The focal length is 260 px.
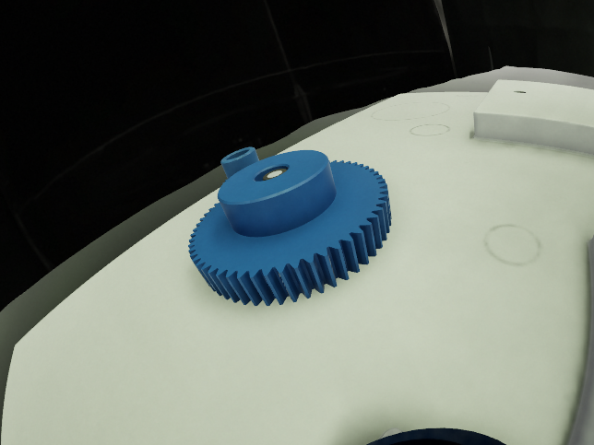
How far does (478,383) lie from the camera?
29 mm

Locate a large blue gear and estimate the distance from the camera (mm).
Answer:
(254, 225), 65 mm

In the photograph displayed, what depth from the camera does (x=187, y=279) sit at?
0.077 m

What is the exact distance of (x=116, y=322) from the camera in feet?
0.224

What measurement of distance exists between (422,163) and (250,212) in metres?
0.072

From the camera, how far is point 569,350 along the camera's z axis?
0.076ft

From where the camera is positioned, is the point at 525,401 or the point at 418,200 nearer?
the point at 525,401

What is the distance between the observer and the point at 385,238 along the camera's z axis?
65 mm

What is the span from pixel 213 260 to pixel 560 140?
0.140m

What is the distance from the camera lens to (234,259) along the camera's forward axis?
61 mm

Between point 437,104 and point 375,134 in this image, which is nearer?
point 375,134

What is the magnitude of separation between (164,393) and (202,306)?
0.085 ft

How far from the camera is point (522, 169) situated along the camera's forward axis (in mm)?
70

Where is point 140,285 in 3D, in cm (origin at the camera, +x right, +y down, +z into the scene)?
(-5.7, 2.3, 8.3)

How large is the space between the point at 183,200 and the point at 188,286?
10.0cm

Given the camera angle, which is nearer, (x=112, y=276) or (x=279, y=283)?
(x=279, y=283)

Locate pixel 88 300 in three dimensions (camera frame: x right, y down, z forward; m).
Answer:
(-0.089, 0.033, 0.085)

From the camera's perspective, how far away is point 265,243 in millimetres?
63
